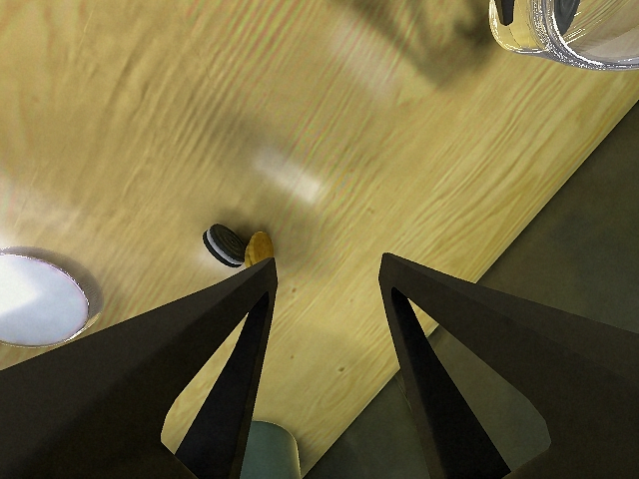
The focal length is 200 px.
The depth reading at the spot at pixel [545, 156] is 228 mm.
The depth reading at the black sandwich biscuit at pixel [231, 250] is 151 mm.
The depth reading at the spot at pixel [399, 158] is 194 mm.
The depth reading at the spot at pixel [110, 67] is 135 mm.
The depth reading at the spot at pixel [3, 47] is 123 mm.
